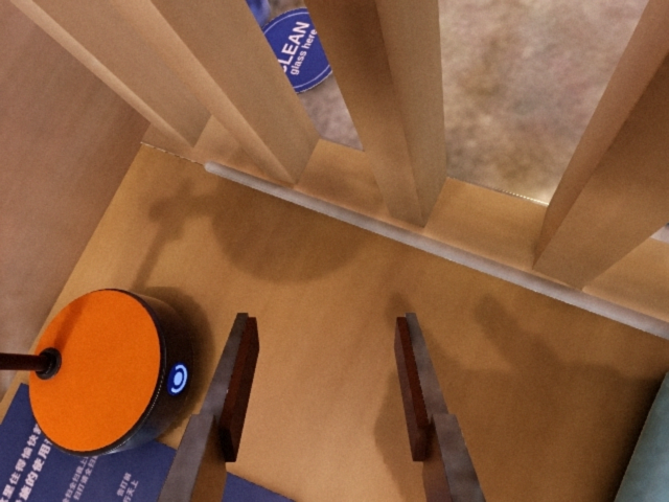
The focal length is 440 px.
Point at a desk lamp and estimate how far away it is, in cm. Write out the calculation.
Location: (117, 368)
Opposite edges: (65, 305), (153, 439)
Apparent span = sqrt((153 - 65)**2 + (439 - 305)**2) = 160 px
True span ~ 10.8 cm
Distance = focal length * true span / apparent span = 440 * 10.8 / 160 = 29.7 cm
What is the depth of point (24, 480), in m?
0.32
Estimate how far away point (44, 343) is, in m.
0.30
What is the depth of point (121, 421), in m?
0.27
